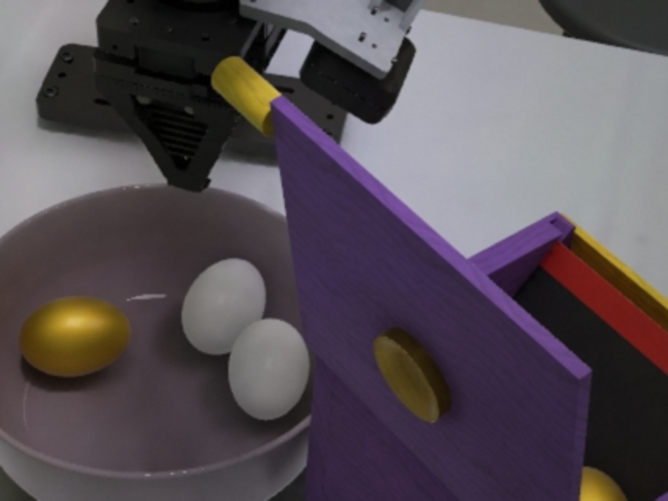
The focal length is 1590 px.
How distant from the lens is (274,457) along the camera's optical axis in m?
0.781

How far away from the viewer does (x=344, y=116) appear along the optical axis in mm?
1036

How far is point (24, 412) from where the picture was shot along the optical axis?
862 mm

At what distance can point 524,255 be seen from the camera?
0.776m

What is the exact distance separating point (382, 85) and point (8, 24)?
1.694 ft

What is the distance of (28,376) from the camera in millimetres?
880

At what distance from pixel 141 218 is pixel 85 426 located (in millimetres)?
127

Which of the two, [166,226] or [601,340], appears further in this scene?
[166,226]

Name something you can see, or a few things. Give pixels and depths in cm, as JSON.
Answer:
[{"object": "white egg", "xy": [241, 301], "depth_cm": 87.8}, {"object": "gold egg", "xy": [64, 327], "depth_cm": 85.3}]

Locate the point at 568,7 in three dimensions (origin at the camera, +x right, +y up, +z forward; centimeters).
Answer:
(24.3, 25.2, 165.2)

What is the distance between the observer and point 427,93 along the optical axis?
3.577 ft

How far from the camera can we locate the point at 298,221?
0.644m

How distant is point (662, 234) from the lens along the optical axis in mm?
1006

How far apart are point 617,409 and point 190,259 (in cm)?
28.6

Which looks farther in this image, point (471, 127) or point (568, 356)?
point (471, 127)

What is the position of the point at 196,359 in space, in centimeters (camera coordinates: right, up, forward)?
(-7.8, -6.2, 89.8)

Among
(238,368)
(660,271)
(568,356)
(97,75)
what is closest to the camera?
(568,356)

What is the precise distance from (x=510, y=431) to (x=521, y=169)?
479mm
